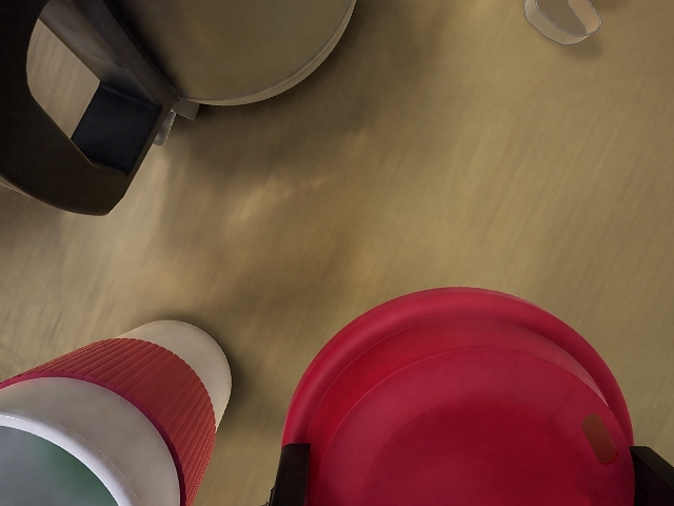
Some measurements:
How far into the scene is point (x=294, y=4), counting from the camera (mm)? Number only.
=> 213
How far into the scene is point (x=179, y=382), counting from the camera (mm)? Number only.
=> 232
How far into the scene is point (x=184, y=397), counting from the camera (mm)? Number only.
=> 226
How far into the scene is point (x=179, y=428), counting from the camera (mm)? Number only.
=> 207
